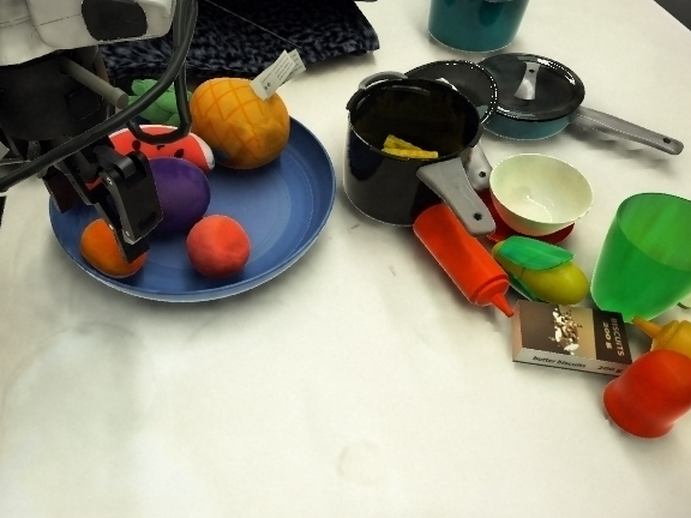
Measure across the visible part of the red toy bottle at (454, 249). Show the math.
Actual size: about 11.0 cm
Edges: (422, 212), (512, 315)
Size in the image = sqrt((512 - 422)^2 + (315 - 212)^2) = 137 px
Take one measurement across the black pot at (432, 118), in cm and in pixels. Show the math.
Actual size: about 10.5 cm
Edges: (344, 149), (472, 156)
Size in the image = sqrt((472 - 344)^2 + (156 - 149)^2) = 128 px
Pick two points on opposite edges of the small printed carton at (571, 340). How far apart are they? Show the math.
Actual size: about 4.8 cm
Edges: (567, 369), (576, 307)
Size in the image = sqrt((576 - 567)^2 + (369 - 307)^2) = 63 px
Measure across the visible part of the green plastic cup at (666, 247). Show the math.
Actual size: about 9.3 cm
Edges: (639, 317), (686, 199)
Size in the image = sqrt((686 - 639)^2 + (317 - 199)^2) = 127 px
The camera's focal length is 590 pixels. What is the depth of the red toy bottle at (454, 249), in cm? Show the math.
Distance from the camera = focal length * actual size / size in the image = 590 * 11.0 / 137 = 47.4 cm
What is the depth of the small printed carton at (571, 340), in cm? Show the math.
Distance from the camera = focal length * actual size / size in the image = 590 * 4.8 / 63 = 45.0 cm
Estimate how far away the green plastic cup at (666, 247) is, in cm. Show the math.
Distance from the camera = focal length * actual size / size in the image = 590 * 9.3 / 127 = 43.2 cm
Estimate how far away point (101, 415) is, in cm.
42.1
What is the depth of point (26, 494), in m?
0.39
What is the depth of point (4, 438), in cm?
41.2
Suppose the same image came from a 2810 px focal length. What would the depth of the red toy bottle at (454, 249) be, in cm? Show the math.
Distance from the camera = focal length * actual size / size in the image = 2810 * 11.0 / 137 = 225.6 cm
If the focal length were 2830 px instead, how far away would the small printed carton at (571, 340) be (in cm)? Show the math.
Distance from the camera = focal length * actual size / size in the image = 2830 * 4.8 / 63 = 215.6 cm
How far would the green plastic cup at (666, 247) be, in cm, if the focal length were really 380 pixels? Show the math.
Distance from the camera = focal length * actual size / size in the image = 380 * 9.3 / 127 = 27.8 cm
